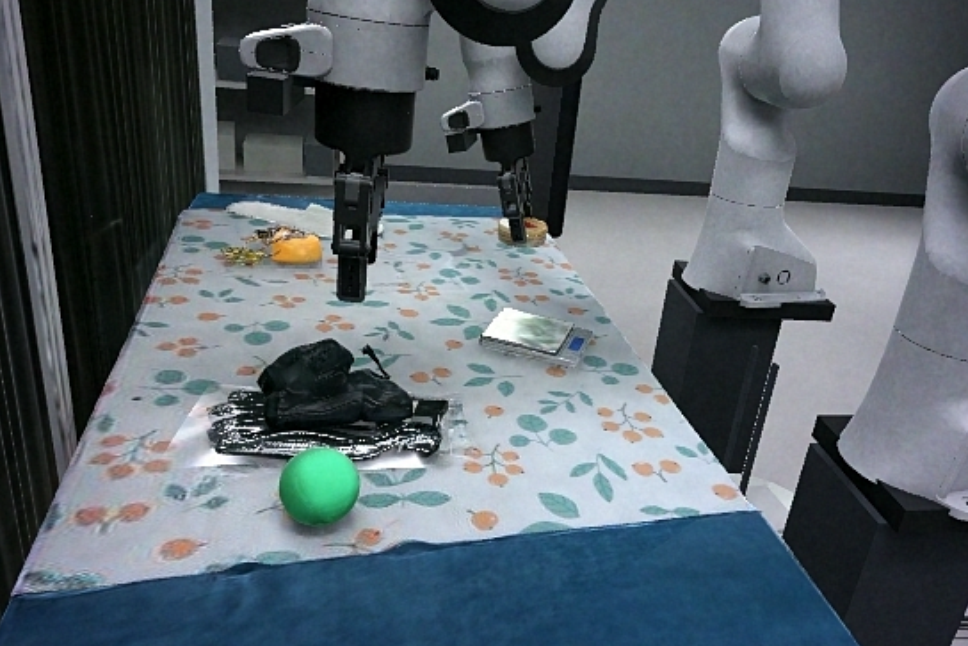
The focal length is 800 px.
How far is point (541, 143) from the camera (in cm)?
227.7
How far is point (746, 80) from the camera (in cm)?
110.3
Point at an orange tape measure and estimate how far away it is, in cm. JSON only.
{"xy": [299, 248], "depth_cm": 113.3}
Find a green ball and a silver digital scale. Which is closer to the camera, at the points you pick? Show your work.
Green ball: at (306, 497), depth ≈ 61.1 cm
Silver digital scale: at (540, 339), depth ≈ 98.4 cm
Comparison: 61.1 < 98.4
Closer to the camera: green ball
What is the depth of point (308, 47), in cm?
56.3
